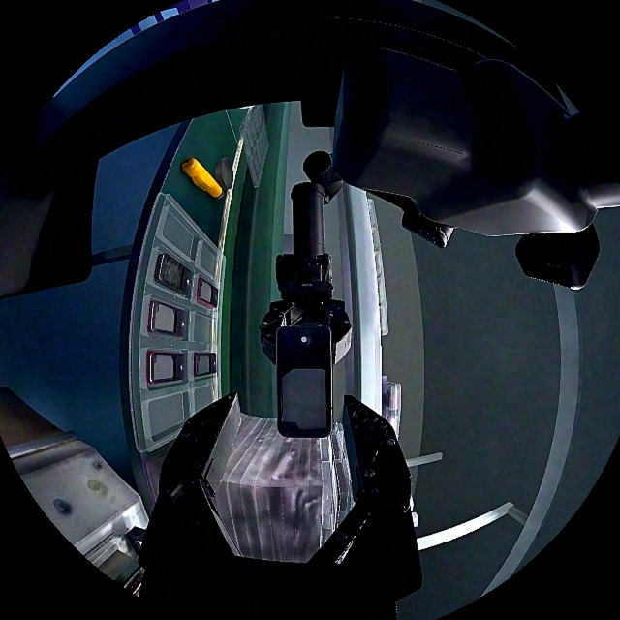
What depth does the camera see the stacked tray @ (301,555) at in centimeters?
21.4
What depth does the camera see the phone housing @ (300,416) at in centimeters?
20.3
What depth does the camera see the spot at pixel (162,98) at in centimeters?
17.3
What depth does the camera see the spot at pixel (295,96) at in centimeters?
23.2
